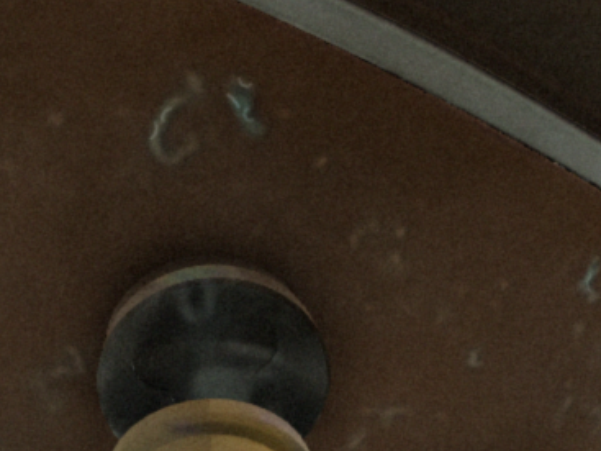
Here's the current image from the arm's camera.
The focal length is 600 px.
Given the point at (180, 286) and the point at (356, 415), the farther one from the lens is the point at (356, 415).
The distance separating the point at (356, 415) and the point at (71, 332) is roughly 0.08 meters.
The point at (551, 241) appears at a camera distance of 0.16 meters.
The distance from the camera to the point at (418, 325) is 0.15 meters.
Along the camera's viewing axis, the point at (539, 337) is 0.16 meters out.
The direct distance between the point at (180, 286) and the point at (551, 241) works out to 0.10 meters.
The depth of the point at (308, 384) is 0.13 meters.
